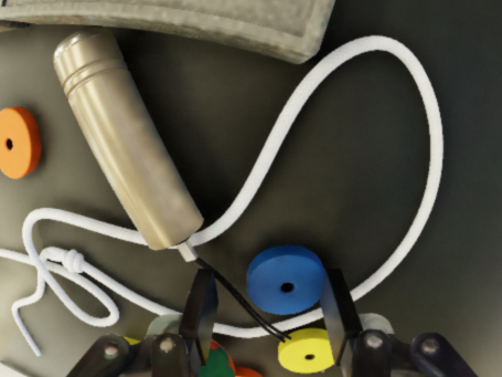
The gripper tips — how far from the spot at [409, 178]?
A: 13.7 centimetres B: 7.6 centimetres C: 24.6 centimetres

B

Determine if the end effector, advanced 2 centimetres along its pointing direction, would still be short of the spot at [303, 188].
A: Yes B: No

B

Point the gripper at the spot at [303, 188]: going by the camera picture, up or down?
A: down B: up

B

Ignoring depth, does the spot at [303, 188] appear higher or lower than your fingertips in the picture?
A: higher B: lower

A

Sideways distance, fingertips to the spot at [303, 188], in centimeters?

right 1.4 centimetres

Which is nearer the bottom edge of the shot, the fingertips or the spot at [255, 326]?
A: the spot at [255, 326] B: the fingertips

A

